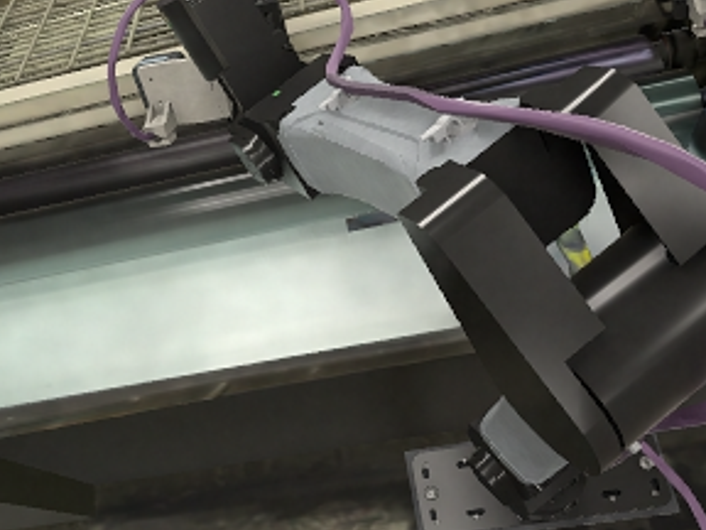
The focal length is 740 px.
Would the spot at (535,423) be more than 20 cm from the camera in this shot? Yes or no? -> yes
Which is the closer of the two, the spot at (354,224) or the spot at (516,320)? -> spot at (516,320)
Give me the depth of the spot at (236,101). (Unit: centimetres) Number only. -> 50.4
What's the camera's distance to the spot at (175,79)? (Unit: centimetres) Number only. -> 58.9
